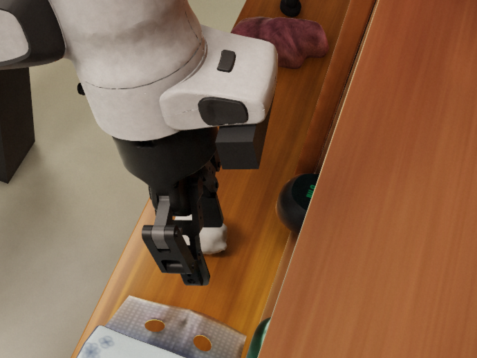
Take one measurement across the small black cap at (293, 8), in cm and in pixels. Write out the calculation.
Actual size ≈ 2.8 cm
Edges: (280, 8), (301, 8)
Apparent size = 301 − 280 = 21 px
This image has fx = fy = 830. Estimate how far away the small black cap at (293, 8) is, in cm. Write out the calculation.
Distance = focal length × actual size / apparent size = 830 × 2.8 / 21 = 110.7 cm
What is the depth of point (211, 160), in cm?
69.1
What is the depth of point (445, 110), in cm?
53.3
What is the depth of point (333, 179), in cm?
48.8
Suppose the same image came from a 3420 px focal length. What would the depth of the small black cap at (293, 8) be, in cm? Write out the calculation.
Distance = focal length × actual size / apparent size = 3420 × 2.8 / 21 = 456.0 cm
